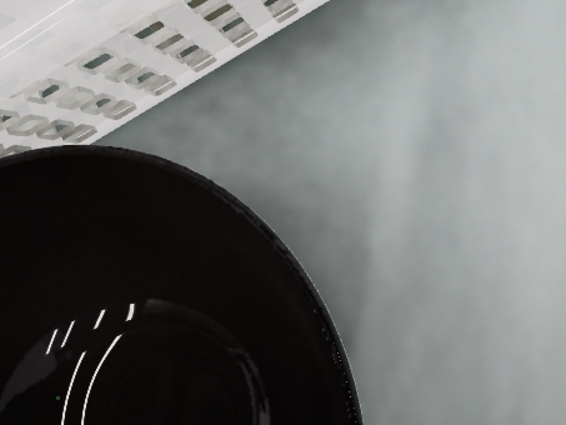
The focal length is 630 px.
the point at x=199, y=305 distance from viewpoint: 0.16m
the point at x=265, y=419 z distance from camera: 0.15m
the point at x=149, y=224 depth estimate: 0.15m
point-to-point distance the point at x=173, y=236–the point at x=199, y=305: 0.02m
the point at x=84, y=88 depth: 0.14m
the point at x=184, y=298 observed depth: 0.16m
